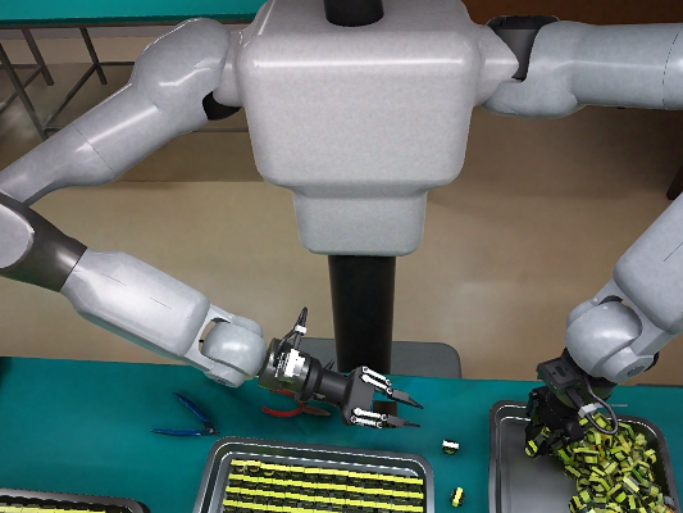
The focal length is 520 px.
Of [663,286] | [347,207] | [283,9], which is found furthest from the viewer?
[347,207]

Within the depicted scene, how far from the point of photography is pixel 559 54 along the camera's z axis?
609mm

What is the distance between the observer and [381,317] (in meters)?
1.040

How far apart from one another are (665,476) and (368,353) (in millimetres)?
551

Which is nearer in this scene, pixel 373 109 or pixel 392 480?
pixel 373 109

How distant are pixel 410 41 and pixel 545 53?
0.518 ft

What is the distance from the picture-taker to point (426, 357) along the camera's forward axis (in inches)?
63.50

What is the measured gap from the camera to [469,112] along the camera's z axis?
2.226 feet

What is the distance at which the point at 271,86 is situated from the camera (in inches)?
25.41

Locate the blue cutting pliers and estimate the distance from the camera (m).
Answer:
(189,404), 0.972 m

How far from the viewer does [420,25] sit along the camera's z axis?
634 mm

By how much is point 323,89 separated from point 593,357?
1.507ft

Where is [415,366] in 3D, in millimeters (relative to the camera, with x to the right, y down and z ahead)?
(225, 333, 1592)

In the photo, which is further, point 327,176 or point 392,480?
point 392,480

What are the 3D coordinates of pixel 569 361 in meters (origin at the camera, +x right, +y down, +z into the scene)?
(0.299, 0.137, 0.693)

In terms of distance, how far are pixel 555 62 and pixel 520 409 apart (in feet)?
1.942

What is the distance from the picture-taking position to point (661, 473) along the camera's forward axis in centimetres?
84.8

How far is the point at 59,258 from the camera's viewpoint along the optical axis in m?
0.645
